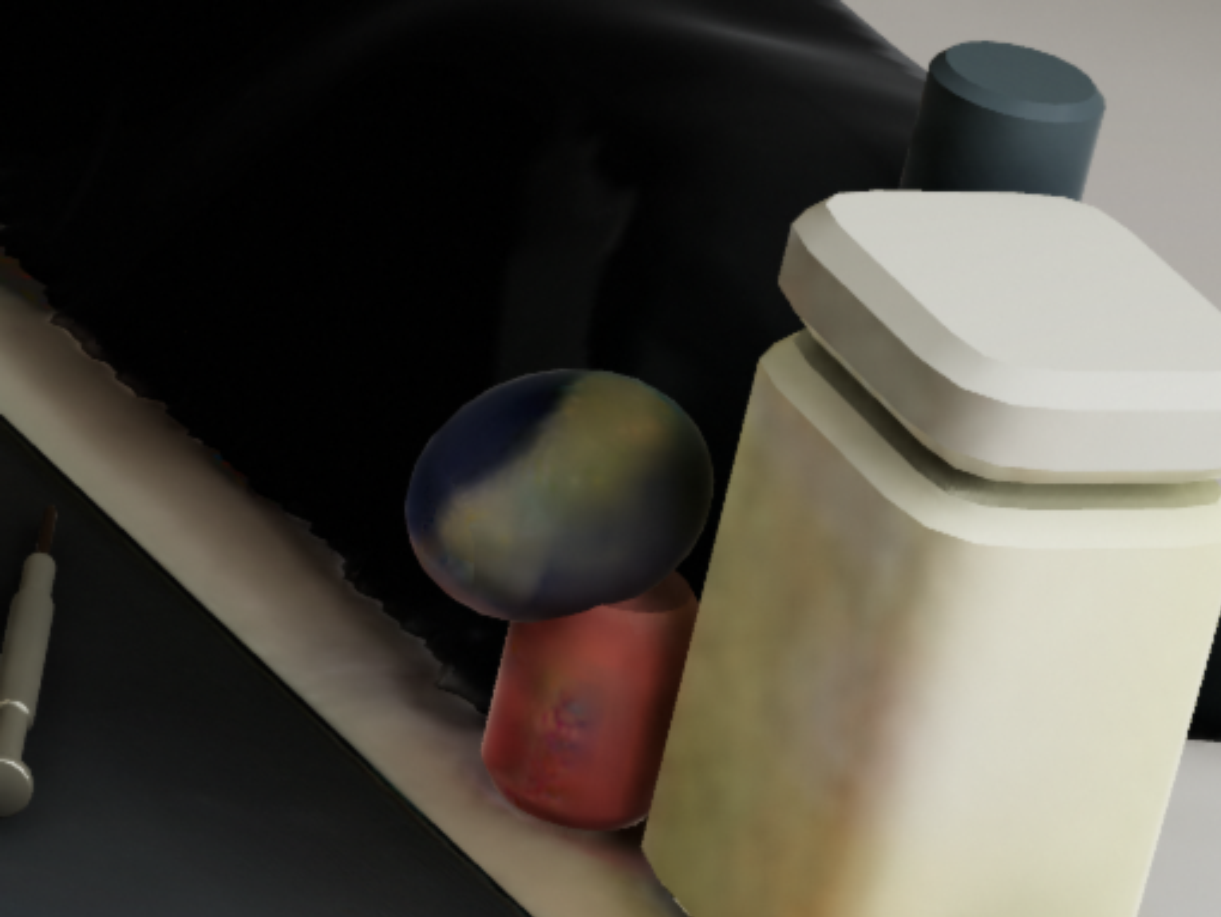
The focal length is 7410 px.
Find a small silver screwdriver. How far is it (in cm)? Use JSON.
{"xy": [39, 573], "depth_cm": 83.1}
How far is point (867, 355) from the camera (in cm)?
77.1
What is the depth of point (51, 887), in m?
0.776
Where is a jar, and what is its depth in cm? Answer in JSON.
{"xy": [989, 733], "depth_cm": 77.5}
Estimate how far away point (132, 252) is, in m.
0.926
